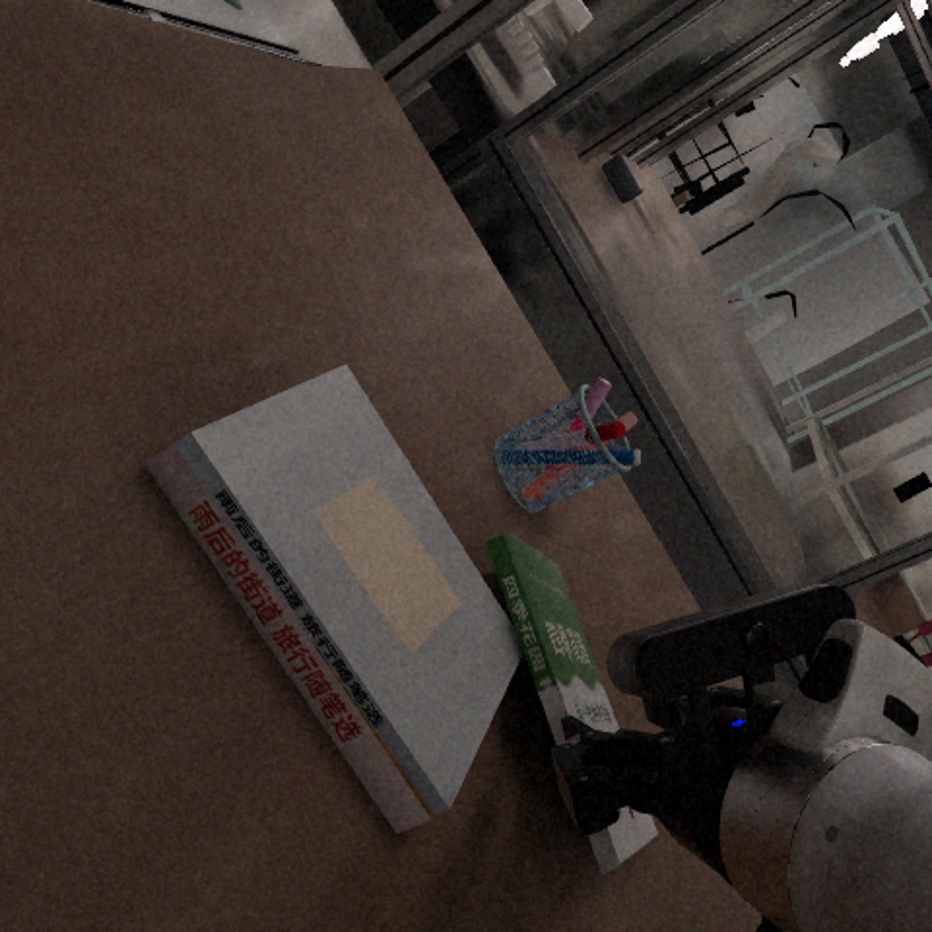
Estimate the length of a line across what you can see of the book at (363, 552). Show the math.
True span ~ 23.4 cm
Edges: (258, 402), (487, 731)
Span in pixels = sqrt((487 - 258)**2 + (731 - 402)**2) = 401 px
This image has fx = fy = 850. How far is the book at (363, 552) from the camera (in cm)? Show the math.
Distance = focal length * true span / span in pixels = 850 * 23.4 / 401 = 49.6 cm
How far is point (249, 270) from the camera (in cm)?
58.2
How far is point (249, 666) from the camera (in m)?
0.420
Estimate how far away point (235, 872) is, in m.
0.361
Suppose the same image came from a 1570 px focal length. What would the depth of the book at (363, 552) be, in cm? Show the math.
Distance = focal length * true span / span in pixels = 1570 * 23.4 / 401 = 91.6 cm
